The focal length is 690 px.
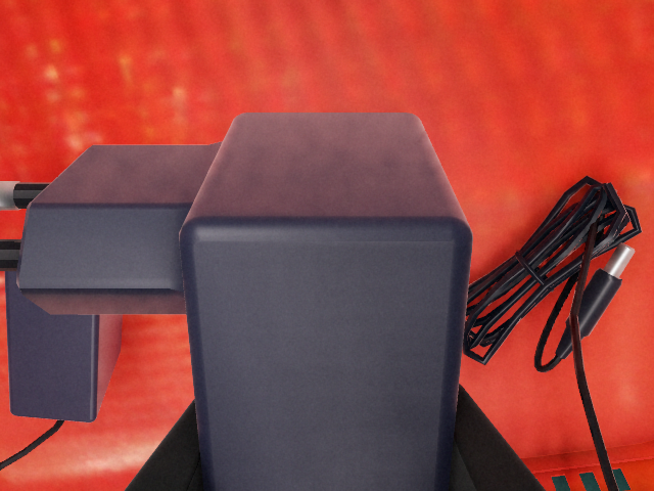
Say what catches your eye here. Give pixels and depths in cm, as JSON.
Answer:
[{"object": "dark adapter", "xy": [293, 331], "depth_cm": 6.8}]

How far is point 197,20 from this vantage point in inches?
8.49

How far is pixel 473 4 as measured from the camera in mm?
212

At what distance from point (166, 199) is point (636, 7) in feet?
0.622

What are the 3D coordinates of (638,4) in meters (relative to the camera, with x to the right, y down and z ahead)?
(0.095, -0.073, 0.211)

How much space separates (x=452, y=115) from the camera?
227 millimetres

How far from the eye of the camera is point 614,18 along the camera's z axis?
0.700 ft

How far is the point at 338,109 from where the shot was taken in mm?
227

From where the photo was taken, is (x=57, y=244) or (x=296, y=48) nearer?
(x=57, y=244)

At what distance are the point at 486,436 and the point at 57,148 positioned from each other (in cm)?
20.1

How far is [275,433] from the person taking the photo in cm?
7.3

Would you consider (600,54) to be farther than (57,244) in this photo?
Yes

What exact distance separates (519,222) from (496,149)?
0.094 ft

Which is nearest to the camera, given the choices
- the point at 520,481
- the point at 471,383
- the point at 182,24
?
the point at 520,481

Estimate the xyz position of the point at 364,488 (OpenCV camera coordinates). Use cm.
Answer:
(0.4, 2.7, 7.7)

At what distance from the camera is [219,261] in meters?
0.065

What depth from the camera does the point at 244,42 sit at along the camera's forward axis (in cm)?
21.8

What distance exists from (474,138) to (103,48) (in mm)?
124
